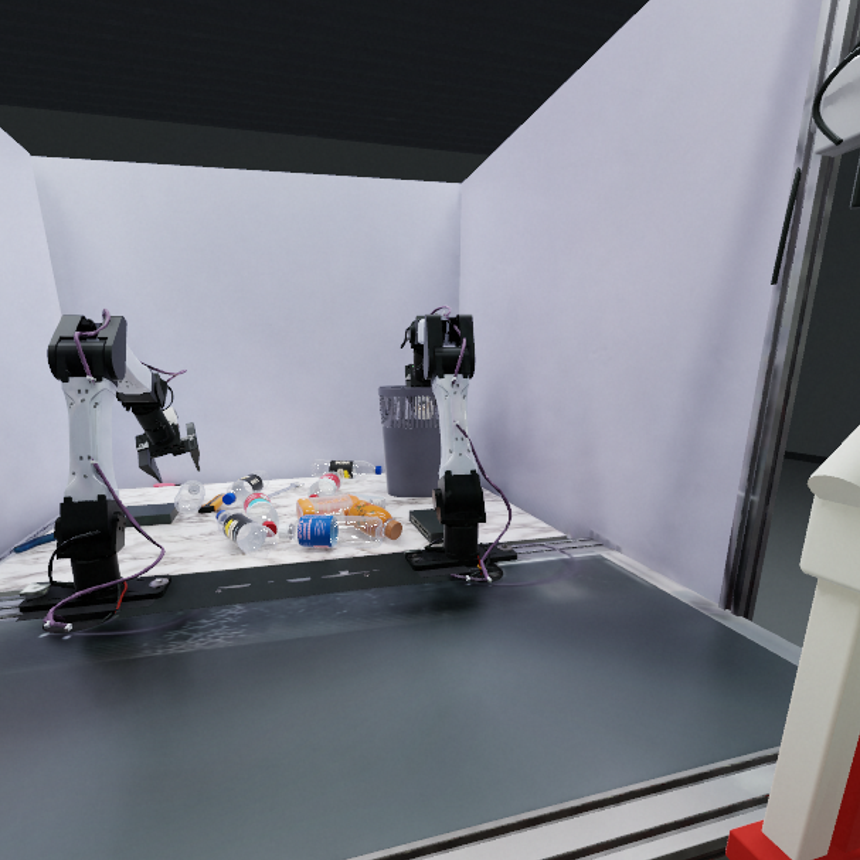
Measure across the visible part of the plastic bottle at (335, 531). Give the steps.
Actual size: about 19.4 cm
Endpoints: (286, 530), (383, 533)
Size in pixels = sqrt((383 - 286)^2 + (533 - 530)^2) = 97 px
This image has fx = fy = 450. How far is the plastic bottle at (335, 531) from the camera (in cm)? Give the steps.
Distance = focal length * actual size / size in pixels = 450 * 19.4 / 97 = 90.0 cm
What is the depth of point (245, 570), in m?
0.805
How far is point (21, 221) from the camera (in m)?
1.140
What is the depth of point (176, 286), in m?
1.352
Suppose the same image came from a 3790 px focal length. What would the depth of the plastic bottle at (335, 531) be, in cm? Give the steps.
Distance = focal length * actual size / size in pixels = 3790 * 19.4 / 97 = 758.0 cm
